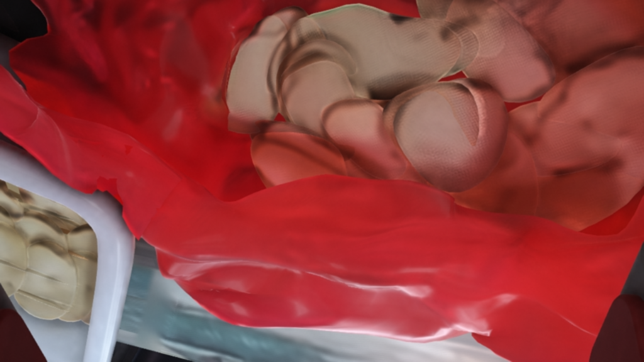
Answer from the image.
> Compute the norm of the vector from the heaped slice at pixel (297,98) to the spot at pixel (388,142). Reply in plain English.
Best guess: 44 mm.
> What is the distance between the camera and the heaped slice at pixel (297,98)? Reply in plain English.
The camera is 309 mm from the heaped slice at pixel (297,98).
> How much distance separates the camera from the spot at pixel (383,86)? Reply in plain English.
Close to 293 mm.
